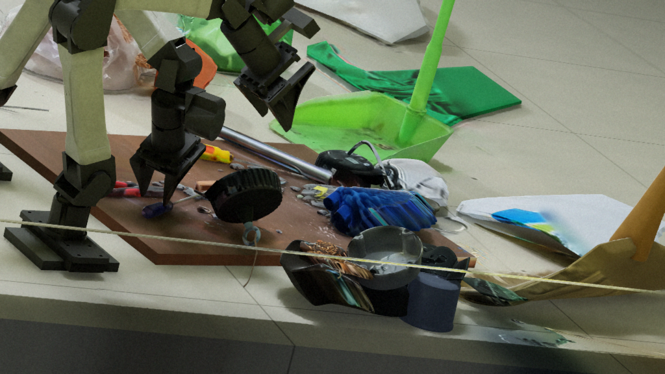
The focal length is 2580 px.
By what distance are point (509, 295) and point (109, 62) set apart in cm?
113.1

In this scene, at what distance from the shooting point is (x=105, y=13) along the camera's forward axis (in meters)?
3.991

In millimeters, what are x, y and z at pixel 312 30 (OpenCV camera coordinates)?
(-33, -256, 4211)

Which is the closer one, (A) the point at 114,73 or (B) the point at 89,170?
(B) the point at 89,170

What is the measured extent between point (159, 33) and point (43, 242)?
402 mm

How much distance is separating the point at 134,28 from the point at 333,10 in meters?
2.035

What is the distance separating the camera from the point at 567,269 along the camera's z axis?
441.8 cm

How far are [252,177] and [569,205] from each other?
86.8cm

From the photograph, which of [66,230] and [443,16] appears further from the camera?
[443,16]

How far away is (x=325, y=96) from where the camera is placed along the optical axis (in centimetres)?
529.5

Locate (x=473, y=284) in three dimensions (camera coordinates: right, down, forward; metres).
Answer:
(0.240, 0.166, 4.375)

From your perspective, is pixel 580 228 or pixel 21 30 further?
pixel 580 228

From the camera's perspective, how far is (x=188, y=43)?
5.247 metres

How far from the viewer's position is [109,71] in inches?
201.68

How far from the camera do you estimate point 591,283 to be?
14.734ft

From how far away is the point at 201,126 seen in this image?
4264 mm

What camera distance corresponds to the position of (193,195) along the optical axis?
4541mm
